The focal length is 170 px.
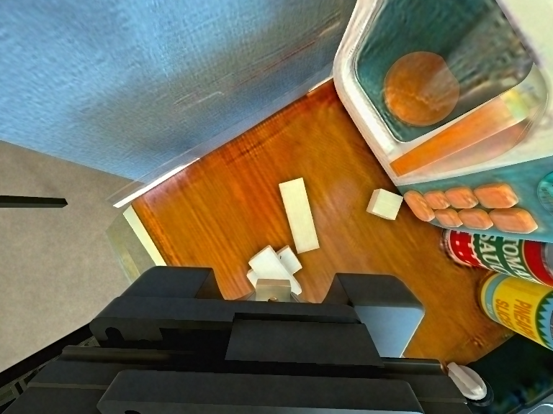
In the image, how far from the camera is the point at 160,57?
22.9 centimetres

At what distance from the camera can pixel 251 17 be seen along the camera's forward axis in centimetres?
23.9

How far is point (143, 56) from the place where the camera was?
219 mm

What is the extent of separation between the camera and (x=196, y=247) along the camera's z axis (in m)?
0.21

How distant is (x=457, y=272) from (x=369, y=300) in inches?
10.76

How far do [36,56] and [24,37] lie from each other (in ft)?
0.05

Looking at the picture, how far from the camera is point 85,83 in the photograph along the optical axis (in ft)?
0.70

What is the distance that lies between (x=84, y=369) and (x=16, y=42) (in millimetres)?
322

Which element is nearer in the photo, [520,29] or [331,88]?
[520,29]

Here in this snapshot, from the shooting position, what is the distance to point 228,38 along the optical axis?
0.819 feet

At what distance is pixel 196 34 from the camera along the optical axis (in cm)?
22.8

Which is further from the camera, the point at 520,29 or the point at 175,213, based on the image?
the point at 175,213

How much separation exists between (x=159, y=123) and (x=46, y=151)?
0.16 metres

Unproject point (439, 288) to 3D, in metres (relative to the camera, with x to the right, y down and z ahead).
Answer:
(0.207, 0.104, 0.211)

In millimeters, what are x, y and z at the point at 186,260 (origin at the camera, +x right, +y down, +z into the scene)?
(-115, 69, 214)

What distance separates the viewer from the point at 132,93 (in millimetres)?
248
